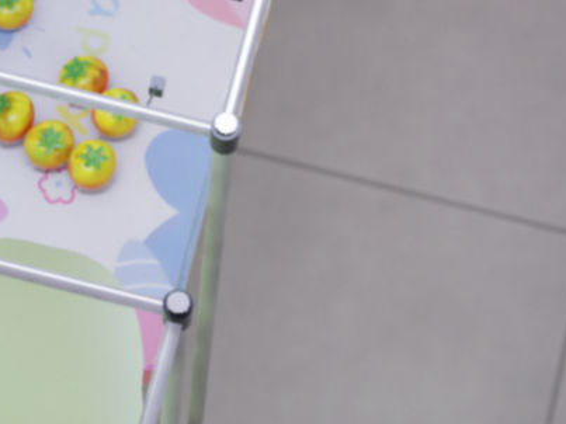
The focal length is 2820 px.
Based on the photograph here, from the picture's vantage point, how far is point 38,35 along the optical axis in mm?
4184

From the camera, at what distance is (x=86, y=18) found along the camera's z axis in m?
4.197

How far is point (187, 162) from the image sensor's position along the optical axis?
4136 mm

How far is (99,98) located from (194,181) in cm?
131.9

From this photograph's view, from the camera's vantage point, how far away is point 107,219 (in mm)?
4102

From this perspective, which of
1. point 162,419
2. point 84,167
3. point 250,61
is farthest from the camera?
point 84,167

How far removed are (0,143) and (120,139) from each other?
0.174 meters

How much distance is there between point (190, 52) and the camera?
418.9cm

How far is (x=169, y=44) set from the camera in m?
4.191

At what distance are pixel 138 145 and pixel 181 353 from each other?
1.295 m

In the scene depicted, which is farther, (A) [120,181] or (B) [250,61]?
(A) [120,181]

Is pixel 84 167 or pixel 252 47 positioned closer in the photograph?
pixel 252 47

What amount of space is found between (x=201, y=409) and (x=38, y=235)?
412mm

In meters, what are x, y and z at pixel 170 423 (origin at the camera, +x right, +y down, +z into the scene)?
(-0.125, 0.236, 3.148)

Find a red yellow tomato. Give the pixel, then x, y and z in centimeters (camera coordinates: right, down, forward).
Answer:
(17,113), at (-38.2, -14.3, 407.5)

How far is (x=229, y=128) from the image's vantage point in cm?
278.5

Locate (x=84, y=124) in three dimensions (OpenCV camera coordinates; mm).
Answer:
(-290, -129, 4145)

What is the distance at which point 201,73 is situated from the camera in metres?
4.180
